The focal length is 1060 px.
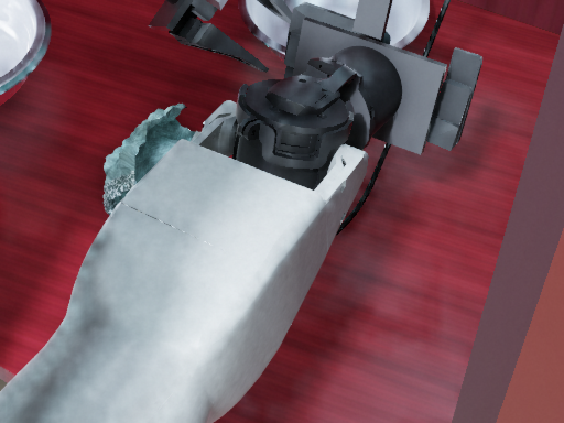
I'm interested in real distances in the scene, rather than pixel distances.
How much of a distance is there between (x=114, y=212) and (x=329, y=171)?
125 millimetres

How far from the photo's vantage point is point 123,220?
1.762 ft

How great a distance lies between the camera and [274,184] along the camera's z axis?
558 mm

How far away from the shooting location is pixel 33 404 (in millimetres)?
476

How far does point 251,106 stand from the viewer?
0.588 m

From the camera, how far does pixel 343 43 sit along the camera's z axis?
0.708 metres

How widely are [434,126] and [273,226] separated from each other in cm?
22.7

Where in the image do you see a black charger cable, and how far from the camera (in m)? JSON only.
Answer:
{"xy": [340, 228], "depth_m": 0.856}

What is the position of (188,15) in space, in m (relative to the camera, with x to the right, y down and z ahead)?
(-0.081, -0.170, 0.921)

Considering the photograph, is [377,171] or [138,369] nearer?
[138,369]

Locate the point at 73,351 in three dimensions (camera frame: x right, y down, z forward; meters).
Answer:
(-0.098, 0.066, 0.497)

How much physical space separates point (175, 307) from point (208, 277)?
0.022 metres

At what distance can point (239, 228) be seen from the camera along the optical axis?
1.750ft

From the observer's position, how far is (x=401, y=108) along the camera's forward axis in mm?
709

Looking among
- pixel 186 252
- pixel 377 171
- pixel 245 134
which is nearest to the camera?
pixel 186 252

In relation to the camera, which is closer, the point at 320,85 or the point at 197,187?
the point at 197,187

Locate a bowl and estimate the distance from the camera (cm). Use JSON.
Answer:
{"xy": [11, 88], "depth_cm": 91.8}

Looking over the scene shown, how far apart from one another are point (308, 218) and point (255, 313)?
6.0 centimetres

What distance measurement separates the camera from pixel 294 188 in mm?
557
